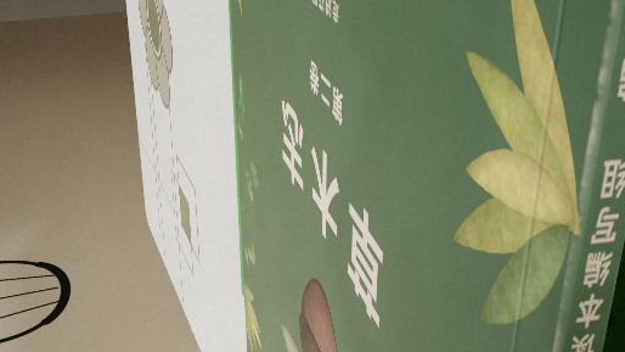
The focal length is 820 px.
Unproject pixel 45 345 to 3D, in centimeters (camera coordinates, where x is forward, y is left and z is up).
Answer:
(186.3, 60.2, -38.2)

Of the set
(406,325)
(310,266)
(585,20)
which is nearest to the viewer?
(585,20)

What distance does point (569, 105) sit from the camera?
0.233 ft

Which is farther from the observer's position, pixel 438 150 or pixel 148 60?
pixel 148 60

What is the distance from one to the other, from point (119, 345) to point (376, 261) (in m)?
1.83

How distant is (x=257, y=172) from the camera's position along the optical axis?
0.22 m

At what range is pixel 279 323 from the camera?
220 mm

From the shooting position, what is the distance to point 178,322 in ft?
6.38

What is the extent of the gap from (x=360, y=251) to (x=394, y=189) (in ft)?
0.08

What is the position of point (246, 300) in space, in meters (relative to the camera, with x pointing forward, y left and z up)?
(0.266, 0.021, -0.040)

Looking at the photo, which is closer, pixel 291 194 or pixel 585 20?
pixel 585 20

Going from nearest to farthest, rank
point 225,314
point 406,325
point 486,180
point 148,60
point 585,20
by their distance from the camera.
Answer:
1. point 585,20
2. point 486,180
3. point 406,325
4. point 225,314
5. point 148,60

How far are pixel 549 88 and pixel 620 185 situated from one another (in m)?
0.01

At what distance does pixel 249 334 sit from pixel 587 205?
20.8 cm

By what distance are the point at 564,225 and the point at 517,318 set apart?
15mm

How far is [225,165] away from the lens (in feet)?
1.14

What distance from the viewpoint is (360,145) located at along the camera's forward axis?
13.4cm

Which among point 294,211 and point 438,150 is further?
point 294,211

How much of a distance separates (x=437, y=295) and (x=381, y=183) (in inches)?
0.95

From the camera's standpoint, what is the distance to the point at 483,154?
89mm

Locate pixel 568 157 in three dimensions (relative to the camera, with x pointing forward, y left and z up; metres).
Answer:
(0.072, -0.022, 0.002)

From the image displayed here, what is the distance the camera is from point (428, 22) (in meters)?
0.10

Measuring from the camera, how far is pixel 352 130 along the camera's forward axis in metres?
0.14
